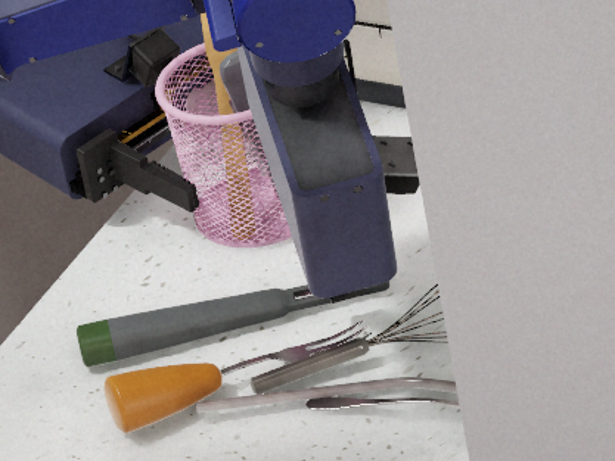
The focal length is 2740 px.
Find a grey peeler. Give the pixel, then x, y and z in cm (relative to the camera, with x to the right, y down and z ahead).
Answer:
[155, 333], at (-8.3, 5.6, 149.1)

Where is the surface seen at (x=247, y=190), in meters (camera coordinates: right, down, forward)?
(-0.035, -0.023, 1.566)

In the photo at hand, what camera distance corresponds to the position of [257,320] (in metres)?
1.50

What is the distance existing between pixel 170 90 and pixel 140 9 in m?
0.36

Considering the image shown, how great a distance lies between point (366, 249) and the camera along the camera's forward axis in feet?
4.49

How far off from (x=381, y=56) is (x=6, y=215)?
1.658ft

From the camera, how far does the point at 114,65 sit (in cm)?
162.1

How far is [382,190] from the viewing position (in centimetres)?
134.1

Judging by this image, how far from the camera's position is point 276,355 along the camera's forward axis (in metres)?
1.47

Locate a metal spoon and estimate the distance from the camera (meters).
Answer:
(325, 404), 1.436 meters

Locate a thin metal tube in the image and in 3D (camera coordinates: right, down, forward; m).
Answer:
(210, 404), at (-0.051, 0.092, 1.441)

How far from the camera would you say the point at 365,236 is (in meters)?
1.36

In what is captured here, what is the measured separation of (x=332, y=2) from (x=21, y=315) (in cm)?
95.2

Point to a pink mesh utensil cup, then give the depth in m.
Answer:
(216,221), 1.563 m

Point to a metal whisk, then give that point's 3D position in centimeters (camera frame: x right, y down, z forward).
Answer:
(353, 346), at (2.4, 6.2, 145.2)

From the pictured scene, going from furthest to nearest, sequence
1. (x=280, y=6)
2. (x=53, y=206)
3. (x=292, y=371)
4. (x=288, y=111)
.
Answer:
(x=53, y=206) → (x=292, y=371) → (x=288, y=111) → (x=280, y=6)

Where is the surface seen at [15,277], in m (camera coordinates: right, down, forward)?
(-0.223, 0.036, 2.090)

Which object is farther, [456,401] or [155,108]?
[155,108]

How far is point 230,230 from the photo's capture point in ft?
5.19

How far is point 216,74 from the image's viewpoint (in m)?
1.57

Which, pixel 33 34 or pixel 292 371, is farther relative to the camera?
pixel 292 371

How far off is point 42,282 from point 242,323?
1.979ft

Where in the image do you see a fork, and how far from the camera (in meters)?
(176, 388), 1.441 meters
